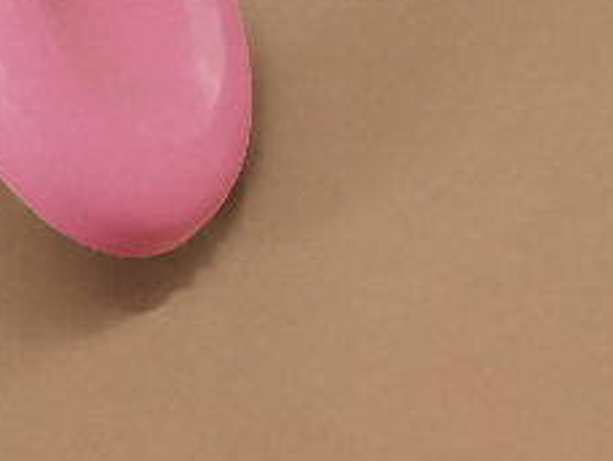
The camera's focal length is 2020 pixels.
Question: Which of these is closer to the viewer: the spot at x=330, y=202 or the pink plate @ x=12, y=17?
Answer: The pink plate @ x=12, y=17

Question: Quick one: depth of the spot at x=520, y=309?
Answer: Approximately 772 mm

Question: Is the distance from the camera to the spot at x=4, y=92 smaller than the distance from the camera to the spot at x=65, y=309? Reply YES or NO.
Answer: YES

Question: Less than 400 mm between the lens and the spot at x=314, y=164? Reply YES or NO.
Answer: NO

